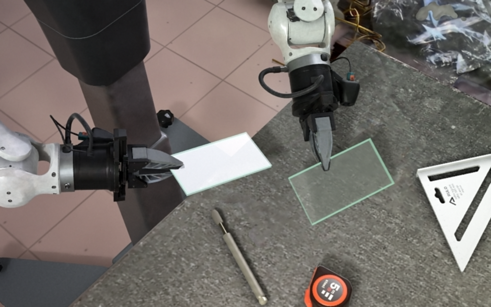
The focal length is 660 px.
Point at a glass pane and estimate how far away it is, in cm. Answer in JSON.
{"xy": [327, 198], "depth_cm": 107.7}
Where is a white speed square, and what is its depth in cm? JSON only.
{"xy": [460, 194], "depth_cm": 109.2}
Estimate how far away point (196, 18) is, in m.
2.63
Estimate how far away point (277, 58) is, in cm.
245.6
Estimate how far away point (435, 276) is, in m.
1.01
